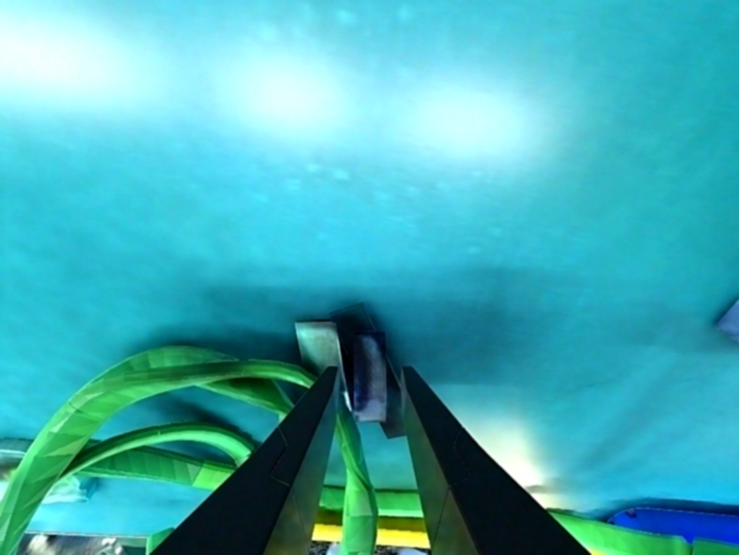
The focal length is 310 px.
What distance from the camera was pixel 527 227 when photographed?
0.366 ft

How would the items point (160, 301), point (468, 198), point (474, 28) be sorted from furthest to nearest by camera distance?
1. point (160, 301)
2. point (468, 198)
3. point (474, 28)

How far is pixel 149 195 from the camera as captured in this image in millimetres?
105

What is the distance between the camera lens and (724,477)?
0.205 meters

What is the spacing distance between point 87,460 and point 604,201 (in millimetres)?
214

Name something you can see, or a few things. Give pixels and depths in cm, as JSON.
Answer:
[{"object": "flat green cable", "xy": [126, 384], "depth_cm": 10.7}]

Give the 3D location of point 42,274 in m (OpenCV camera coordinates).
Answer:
(-0.125, -0.001, 0.121)

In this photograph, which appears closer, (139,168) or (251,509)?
(251,509)

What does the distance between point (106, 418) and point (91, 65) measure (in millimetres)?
111

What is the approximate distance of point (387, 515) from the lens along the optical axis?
0.661ft

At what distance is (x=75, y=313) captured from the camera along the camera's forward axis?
0.131m

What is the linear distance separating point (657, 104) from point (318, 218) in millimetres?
107

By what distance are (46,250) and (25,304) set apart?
0.033 metres

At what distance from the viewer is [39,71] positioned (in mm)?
86

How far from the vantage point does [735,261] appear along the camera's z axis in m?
0.119

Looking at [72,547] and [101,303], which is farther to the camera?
[72,547]

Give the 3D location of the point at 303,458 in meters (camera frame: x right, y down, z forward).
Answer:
(-0.016, 0.043, 0.075)

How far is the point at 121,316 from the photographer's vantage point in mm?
132
